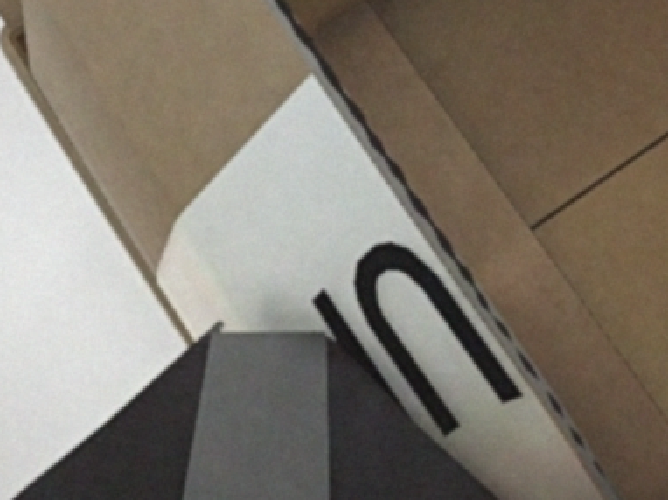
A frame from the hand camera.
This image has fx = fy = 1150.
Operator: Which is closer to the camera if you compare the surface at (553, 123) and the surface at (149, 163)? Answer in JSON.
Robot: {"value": "surface at (149, 163)"}
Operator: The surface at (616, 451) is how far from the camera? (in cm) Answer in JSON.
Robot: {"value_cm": 26.0}
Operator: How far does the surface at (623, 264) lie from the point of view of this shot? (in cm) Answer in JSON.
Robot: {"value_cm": 26.7}
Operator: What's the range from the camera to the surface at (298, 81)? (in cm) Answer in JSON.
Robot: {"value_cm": 11.1}
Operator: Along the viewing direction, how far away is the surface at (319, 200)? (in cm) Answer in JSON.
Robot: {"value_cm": 11.5}
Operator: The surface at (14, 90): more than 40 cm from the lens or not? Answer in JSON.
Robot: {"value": false}
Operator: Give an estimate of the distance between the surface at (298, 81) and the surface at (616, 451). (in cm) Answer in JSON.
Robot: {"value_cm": 17.4}
